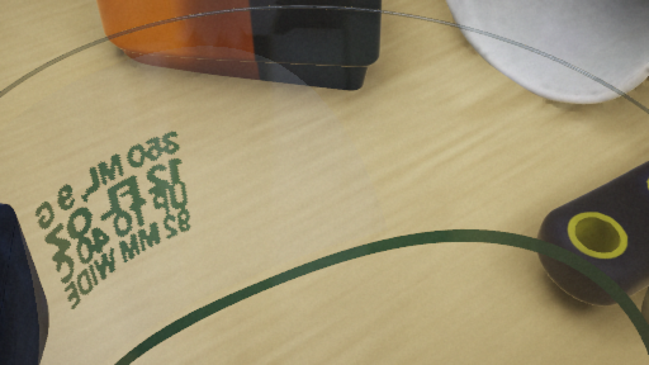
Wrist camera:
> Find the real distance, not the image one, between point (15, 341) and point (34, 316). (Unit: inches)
0.3 inches
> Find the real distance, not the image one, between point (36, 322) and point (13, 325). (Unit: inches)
0.3 inches
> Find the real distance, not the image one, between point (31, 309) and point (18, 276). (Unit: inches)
0.2 inches
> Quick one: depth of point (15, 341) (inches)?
3.5 inches
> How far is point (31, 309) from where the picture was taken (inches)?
3.7 inches
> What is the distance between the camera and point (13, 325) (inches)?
3.5 inches
